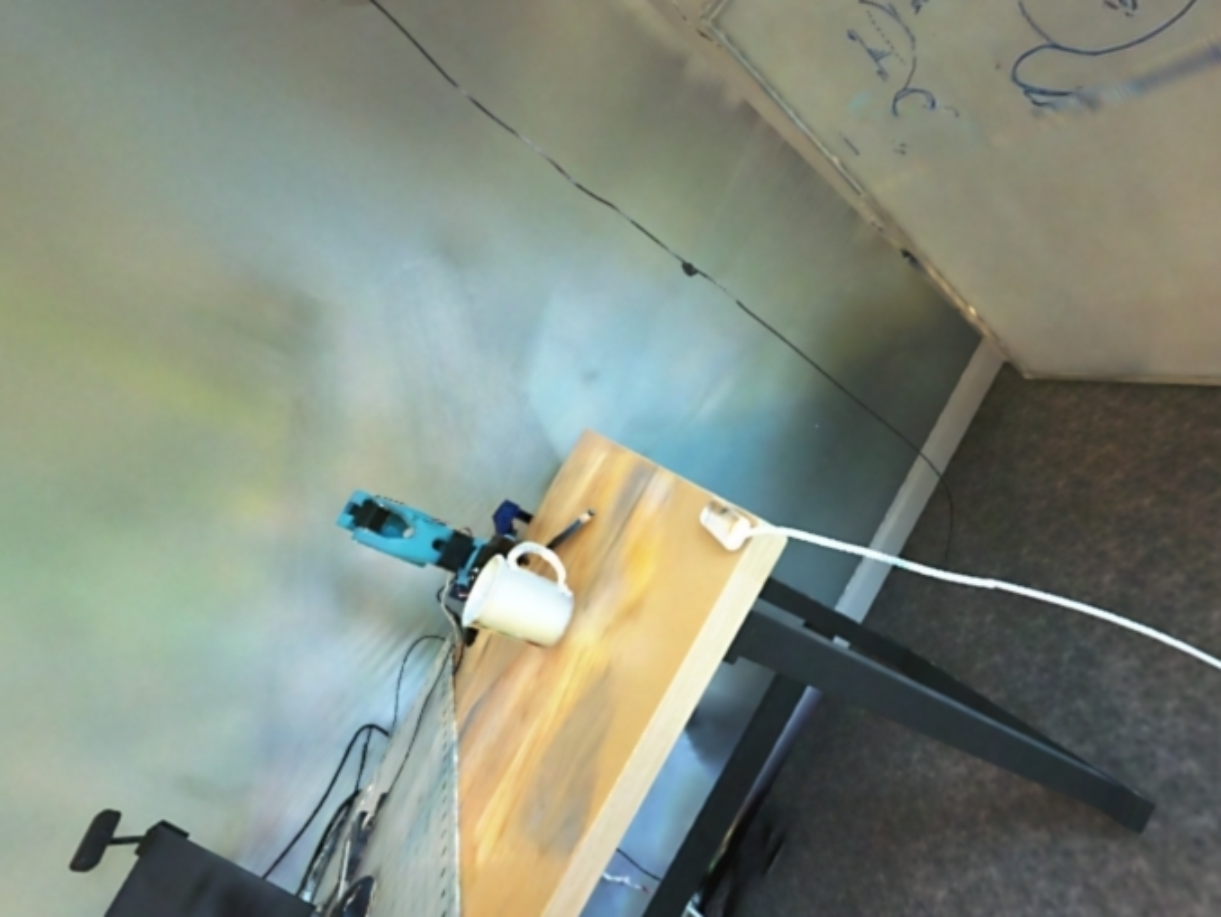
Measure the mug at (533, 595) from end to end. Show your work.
Real span ≈ 11.7 cm
Edges: (478, 578), (573, 607)
Span in the image = √((573 - 478)² + (607 - 578)²) = 99 px
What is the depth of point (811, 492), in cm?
129.6
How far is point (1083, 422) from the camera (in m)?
1.19
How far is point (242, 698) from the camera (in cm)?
92.8
